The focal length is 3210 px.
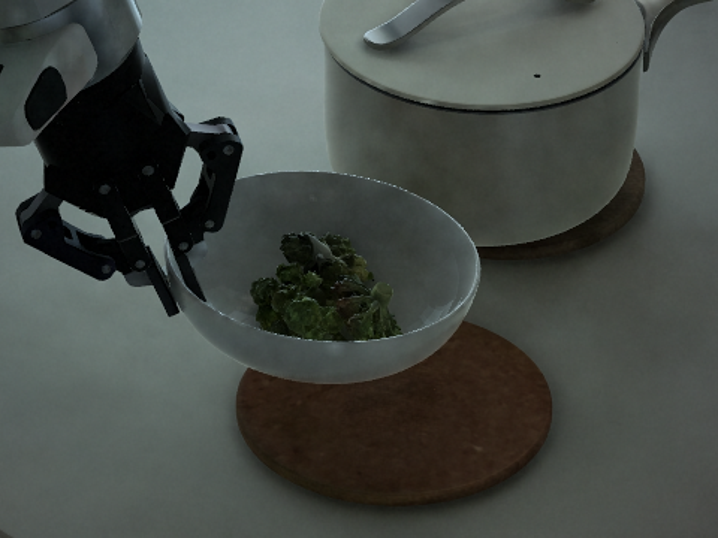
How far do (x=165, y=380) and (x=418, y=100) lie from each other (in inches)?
8.86

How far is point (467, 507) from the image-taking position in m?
1.793

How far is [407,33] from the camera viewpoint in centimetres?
195.8

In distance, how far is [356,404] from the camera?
1859 millimetres

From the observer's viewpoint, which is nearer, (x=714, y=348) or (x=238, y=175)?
(x=714, y=348)

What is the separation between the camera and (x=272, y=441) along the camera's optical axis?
1.828 metres

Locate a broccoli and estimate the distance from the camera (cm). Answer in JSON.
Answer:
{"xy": [365, 313], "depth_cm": 177.9}

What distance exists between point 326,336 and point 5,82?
0.260 meters

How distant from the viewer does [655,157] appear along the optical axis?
6.890ft

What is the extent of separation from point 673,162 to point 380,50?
0.246 meters

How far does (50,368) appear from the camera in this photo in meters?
1.900

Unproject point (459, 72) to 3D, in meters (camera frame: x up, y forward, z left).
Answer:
(0.119, 1.939, -0.061)

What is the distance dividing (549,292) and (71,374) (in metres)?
0.301

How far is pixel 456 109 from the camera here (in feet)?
6.278

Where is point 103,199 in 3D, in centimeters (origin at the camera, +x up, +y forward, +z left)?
(3.8, 172.7, 13.8)

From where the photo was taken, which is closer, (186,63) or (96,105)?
(96,105)

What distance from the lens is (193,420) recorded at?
1858 mm

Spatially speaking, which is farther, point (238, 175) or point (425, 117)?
point (238, 175)
